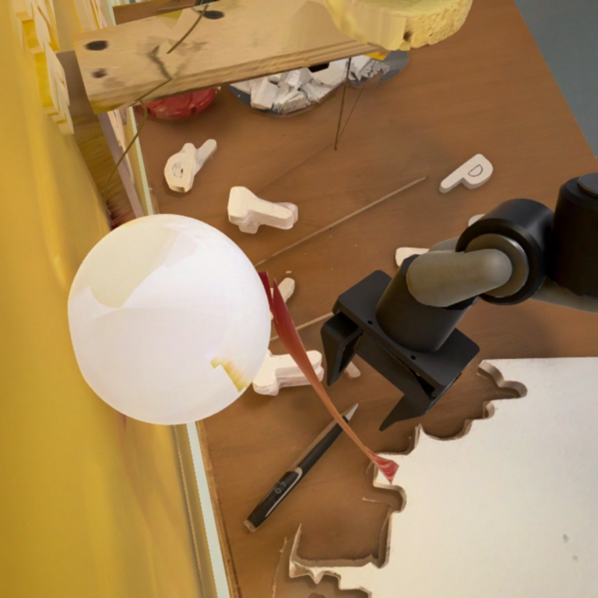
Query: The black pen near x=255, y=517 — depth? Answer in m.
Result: 0.581 m
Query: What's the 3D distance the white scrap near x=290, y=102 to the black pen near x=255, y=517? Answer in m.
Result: 0.444 m
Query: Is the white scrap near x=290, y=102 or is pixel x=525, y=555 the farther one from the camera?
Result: The white scrap near x=290, y=102
